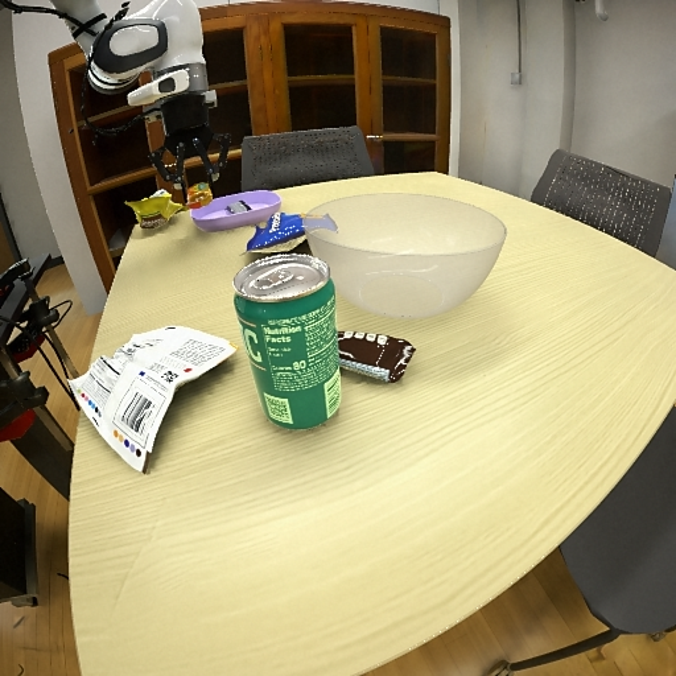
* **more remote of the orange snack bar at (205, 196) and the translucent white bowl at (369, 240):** orange snack bar
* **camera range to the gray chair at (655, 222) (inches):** 23
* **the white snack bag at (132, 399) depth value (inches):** 8
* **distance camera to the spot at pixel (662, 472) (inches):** 17
